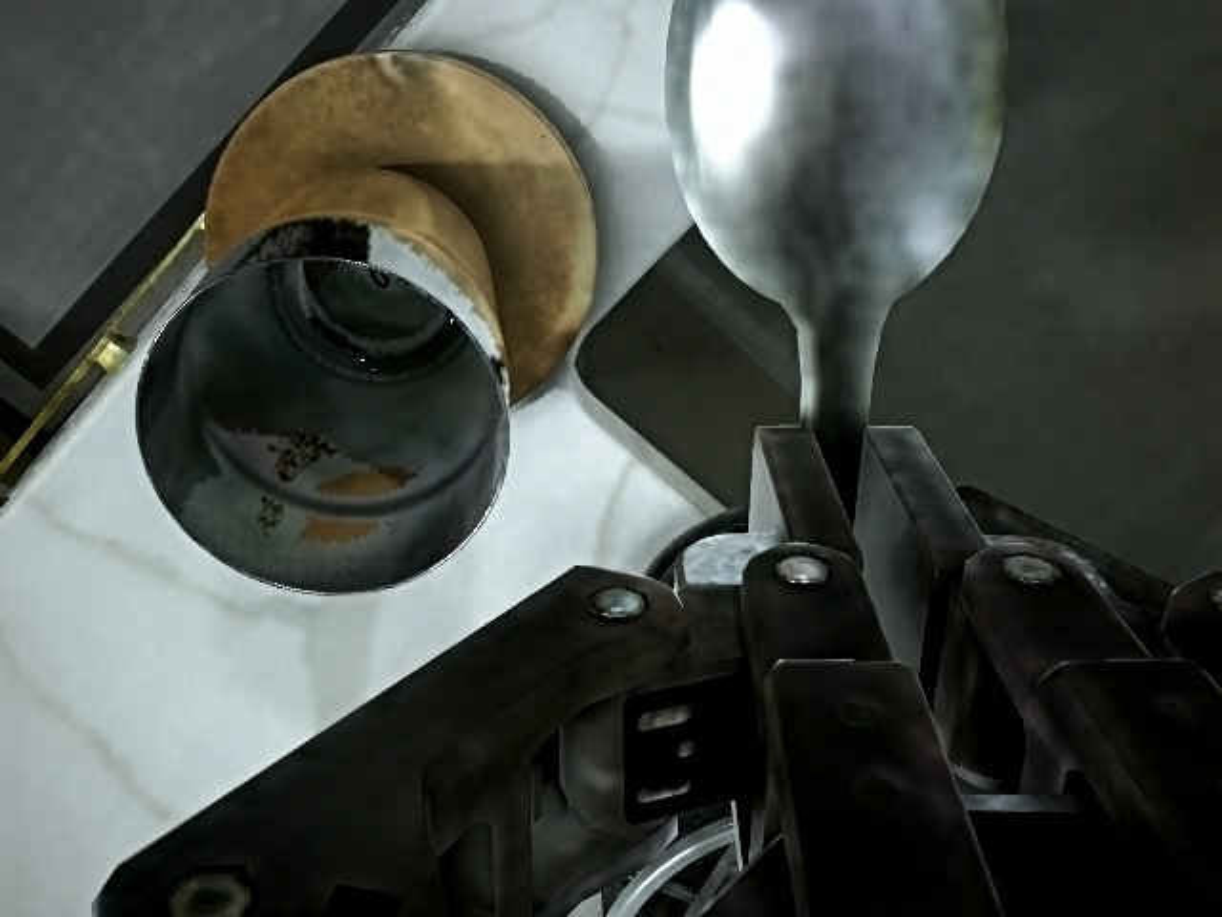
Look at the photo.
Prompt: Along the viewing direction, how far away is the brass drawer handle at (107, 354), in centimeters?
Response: I'd estimate 73.5 centimeters.

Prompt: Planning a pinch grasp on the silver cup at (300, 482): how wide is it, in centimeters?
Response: Maybe 8.0 centimeters.

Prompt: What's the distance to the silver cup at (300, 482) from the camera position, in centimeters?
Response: 28.7 centimeters, roughly.

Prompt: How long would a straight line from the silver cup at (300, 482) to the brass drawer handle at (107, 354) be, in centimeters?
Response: It's about 50.0 centimeters.

